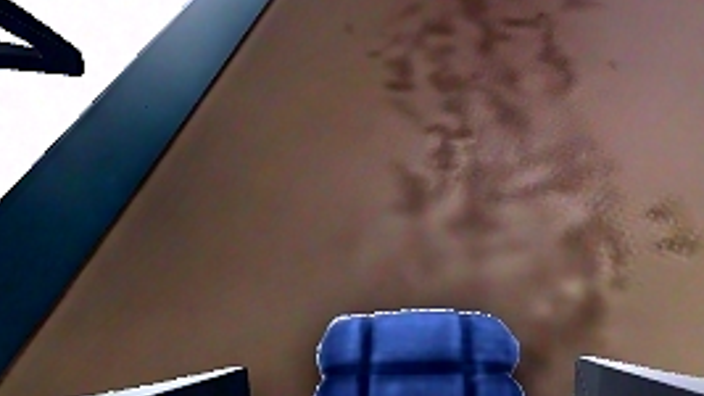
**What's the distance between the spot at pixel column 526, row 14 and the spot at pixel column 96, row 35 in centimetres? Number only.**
166.1

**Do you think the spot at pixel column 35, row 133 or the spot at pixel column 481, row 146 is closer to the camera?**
spot at pixel column 481, row 146

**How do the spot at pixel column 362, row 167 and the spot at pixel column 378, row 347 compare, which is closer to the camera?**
spot at pixel column 378, row 347

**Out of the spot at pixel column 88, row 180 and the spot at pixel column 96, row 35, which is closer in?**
spot at pixel column 88, row 180

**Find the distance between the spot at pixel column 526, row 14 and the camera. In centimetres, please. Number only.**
23.8

